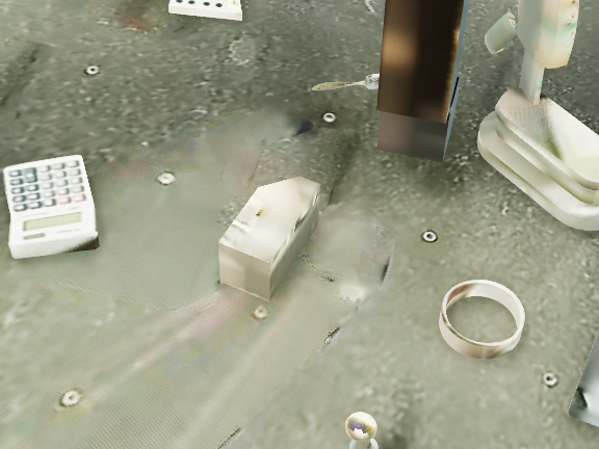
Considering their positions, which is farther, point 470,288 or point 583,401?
point 470,288

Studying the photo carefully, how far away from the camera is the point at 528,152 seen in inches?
54.34

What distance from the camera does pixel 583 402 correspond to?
3.835 feet

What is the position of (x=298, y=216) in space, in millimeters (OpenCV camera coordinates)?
(-1, -8, 1270)

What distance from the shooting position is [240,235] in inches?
49.27

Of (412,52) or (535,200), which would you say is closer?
(412,52)

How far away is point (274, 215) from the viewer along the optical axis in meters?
1.270

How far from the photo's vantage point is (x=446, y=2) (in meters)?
1.084

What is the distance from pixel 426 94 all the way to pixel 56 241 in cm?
42.2

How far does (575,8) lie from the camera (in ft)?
4.133

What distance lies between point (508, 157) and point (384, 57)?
0.299 metres

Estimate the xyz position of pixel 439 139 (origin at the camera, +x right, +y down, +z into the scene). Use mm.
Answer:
(140, -85, 1226)

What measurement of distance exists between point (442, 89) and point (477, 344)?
257 millimetres

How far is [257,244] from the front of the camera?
1244mm

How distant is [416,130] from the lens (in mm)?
1224

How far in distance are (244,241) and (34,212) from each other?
249 millimetres

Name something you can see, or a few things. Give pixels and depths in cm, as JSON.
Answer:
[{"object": "tape roll", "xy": [508, 343], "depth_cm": 122.3}, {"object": "white calculator", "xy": [60, 206], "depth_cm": 134.2}, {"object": "beige block", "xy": [286, 211], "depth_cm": 127.4}, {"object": "dark brown rectangular beam", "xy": [434, 53], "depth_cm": 113.1}, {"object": "stand", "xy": [574, 191], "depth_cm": 134.6}, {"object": "ball-topped metal stem", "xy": [361, 430], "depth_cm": 100.0}]

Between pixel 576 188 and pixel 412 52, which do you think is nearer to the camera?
pixel 412 52
